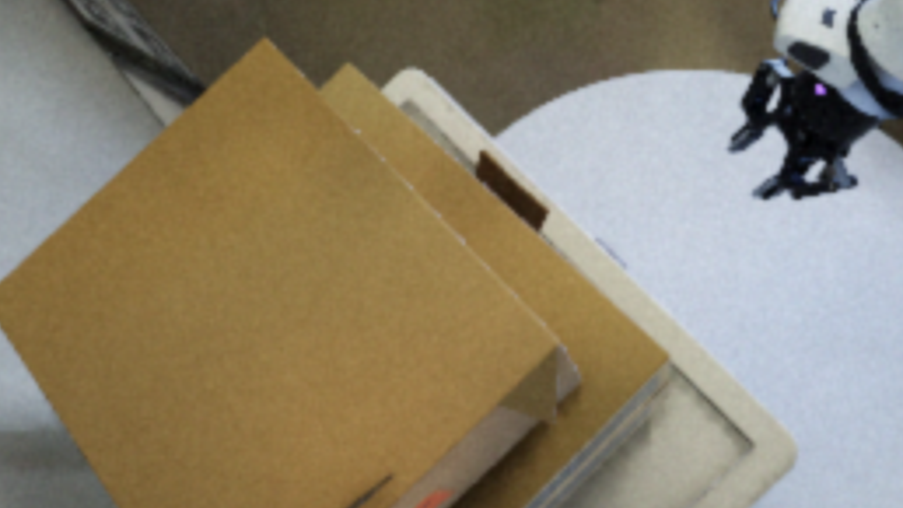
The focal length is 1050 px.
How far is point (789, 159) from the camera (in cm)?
94.2
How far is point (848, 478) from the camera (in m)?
1.488
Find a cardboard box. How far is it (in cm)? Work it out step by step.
Position in the image: (316, 411)
Opposite edges: (115, 501), (430, 210)
Size in pixels = √((430 − 115)² + (501 − 210)²) = 429 px
Actual size ≈ 23.3 cm
Distance = focal length × actual size / size in pixels = 1050 × 23.3 / 429 = 57.0 cm
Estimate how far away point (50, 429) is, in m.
0.870
